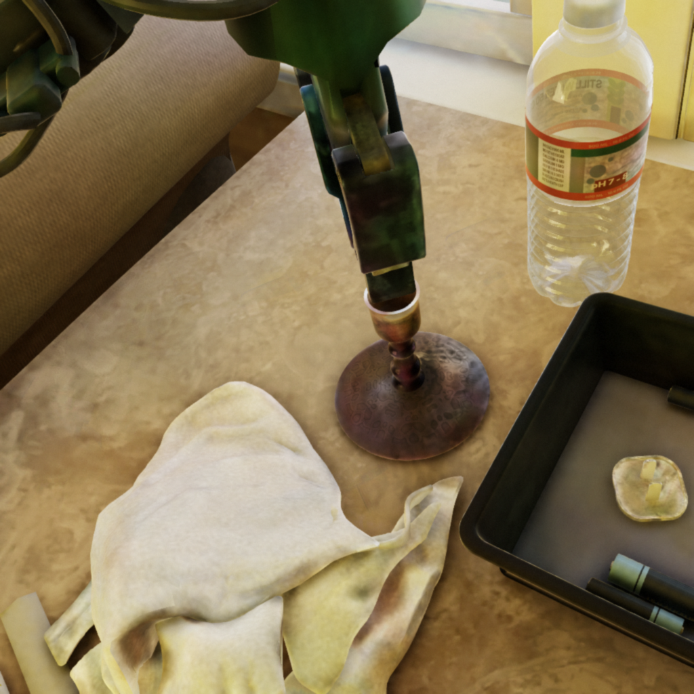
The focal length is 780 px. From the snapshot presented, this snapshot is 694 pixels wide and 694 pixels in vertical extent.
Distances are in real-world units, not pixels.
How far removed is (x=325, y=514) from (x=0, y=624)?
199mm

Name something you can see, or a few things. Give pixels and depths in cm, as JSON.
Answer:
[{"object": "white crumpled cloth", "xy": [236, 580], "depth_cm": 34.9}, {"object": "clear plastic bottle", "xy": [589, 192], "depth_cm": 41.4}, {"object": "dark candle holder", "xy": [438, 401], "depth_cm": 45.4}, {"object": "socket cap", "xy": [667, 498], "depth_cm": 39.8}, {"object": "battery", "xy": [670, 594], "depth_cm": 35.7}]

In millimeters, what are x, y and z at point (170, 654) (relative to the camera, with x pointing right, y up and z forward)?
(-74, -129, 327)

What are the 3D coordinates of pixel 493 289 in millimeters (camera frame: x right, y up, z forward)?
(98, 38, 519)

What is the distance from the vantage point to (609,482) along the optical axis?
410 millimetres

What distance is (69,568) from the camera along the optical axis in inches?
17.53

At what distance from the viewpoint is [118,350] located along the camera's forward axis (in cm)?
54.7

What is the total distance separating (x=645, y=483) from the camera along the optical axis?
405 mm

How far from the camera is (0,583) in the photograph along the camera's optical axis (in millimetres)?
447

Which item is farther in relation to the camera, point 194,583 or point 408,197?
point 194,583

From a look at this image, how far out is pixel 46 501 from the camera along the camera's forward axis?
478mm

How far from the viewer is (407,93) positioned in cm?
76.4

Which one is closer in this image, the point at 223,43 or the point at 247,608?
the point at 247,608

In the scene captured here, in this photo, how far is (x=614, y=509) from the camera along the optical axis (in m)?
0.40

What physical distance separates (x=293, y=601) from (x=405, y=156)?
0.701 ft

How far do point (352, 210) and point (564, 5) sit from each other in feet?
0.59

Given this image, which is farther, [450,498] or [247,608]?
[450,498]

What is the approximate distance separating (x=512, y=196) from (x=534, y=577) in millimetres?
315
